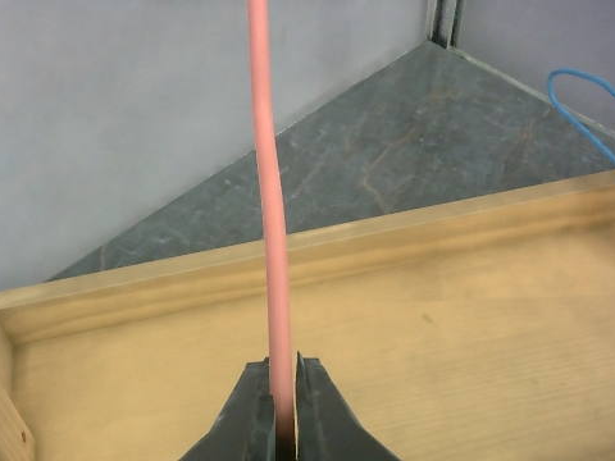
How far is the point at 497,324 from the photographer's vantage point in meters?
0.567

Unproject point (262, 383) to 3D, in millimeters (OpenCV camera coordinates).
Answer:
(-8, 26, 128)

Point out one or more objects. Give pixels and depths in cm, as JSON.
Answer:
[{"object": "thin pink hanger", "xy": [258, 36], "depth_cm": 13.9}]

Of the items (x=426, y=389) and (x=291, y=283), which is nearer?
(x=426, y=389)

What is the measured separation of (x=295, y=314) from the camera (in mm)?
574

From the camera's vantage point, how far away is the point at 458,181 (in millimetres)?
671

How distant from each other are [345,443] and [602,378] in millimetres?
489

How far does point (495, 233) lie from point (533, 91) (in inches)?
9.78

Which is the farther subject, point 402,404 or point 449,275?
point 449,275

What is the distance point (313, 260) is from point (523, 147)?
0.837 ft

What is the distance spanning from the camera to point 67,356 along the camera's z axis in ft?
1.805

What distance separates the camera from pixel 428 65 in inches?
30.79

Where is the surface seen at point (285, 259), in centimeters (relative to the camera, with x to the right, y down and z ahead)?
(-0.4, 0.5, 12.6)

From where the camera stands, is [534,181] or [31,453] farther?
[534,181]

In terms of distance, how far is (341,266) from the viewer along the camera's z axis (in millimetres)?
583

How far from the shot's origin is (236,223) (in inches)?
25.22

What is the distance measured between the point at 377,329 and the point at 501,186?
194 mm

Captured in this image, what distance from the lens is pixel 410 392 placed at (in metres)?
0.530
